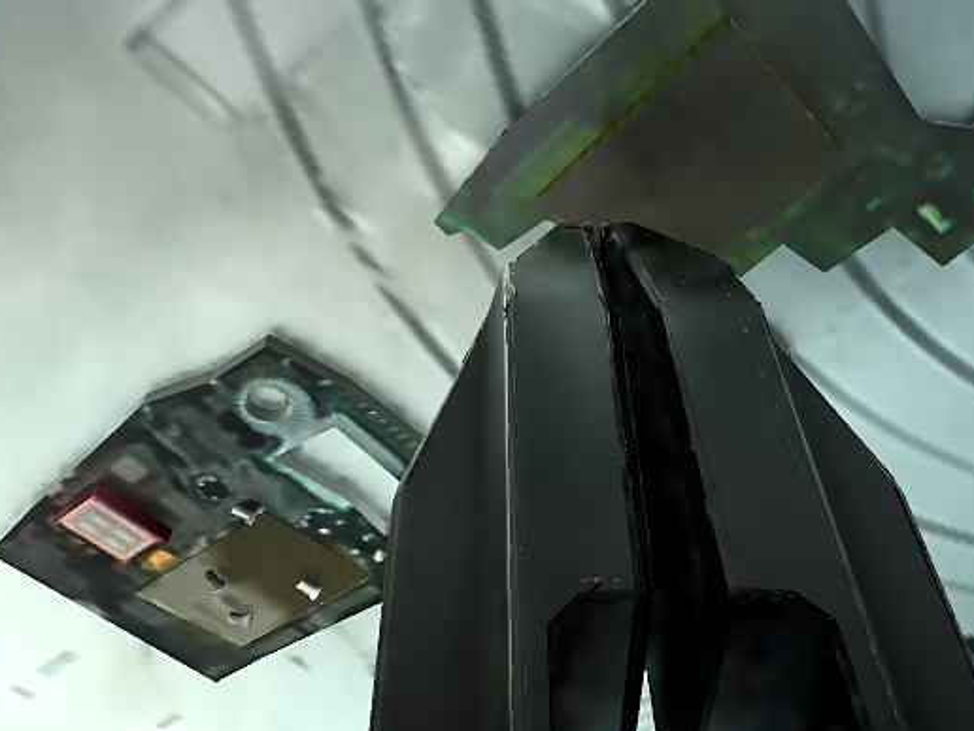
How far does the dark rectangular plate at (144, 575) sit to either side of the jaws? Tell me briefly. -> 6.8 cm to the left, roughly.
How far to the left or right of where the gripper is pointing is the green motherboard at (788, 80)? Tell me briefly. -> Roughly 2.1 cm to the right for the green motherboard.
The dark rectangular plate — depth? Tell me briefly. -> Around 15.6 cm.
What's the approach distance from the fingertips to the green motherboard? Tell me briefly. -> Something like 1.3 cm.
